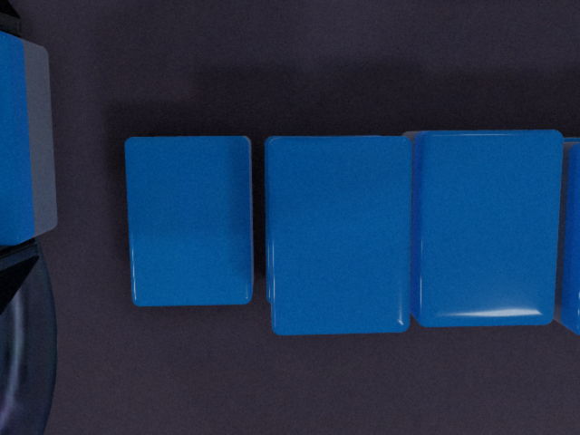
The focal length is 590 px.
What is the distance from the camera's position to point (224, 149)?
0.173m

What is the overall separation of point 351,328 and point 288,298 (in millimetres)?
18

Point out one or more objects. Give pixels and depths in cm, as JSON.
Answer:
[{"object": "blue tile", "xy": [318, 183], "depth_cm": 14.8}]

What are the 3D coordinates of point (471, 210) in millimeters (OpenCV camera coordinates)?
(46, -2, 150)

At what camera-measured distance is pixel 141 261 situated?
0.176 metres

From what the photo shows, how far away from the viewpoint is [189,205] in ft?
0.573

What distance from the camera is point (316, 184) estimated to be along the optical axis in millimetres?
148

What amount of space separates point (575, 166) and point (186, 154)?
10.7cm

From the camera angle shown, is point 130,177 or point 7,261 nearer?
point 7,261

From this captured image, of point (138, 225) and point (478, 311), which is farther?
point (138, 225)

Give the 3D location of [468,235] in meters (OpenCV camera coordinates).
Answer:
(0.046, 0.005, 0.151)

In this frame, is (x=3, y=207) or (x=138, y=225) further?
(x=138, y=225)

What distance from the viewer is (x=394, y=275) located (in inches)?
5.98

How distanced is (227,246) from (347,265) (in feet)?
0.139

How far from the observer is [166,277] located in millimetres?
177

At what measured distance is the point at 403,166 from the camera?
0.148 metres

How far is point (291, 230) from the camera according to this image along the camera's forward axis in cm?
14.9

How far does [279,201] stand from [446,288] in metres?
0.049
